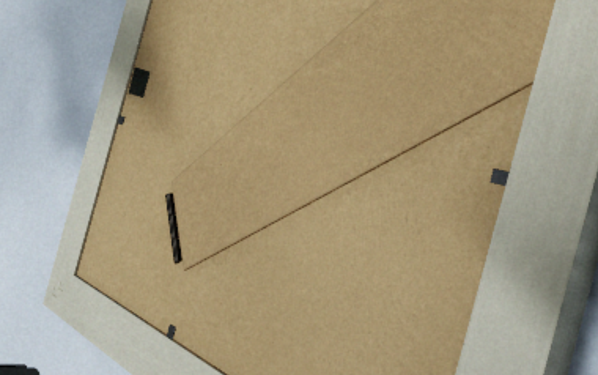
**Question:** depth from camera for point (425, 366)
(in cm) Reply in plain English.
**Answer:** Somewhere near 17.3 centimetres.

**Question:** From where the camera sits, does point (205, 24) lie nearer than point (7, 300)? Reply YES or NO.
**Answer:** YES.

**Question:** Estimate the distance from the camera to point (3, 178). (in cm) Reply in plain English.
**Answer:** Roughly 42.1 centimetres.

**Question:** need distance point (7, 300) to point (521, 170)
(in cm) Reply in plain English.
**Answer:** Estimated: 33.5 centimetres.

**Question:** I'd like the distance from the camera to point (417, 300). (in cm) Reply in plain English.
**Answer:** About 17.8 centimetres from the camera.

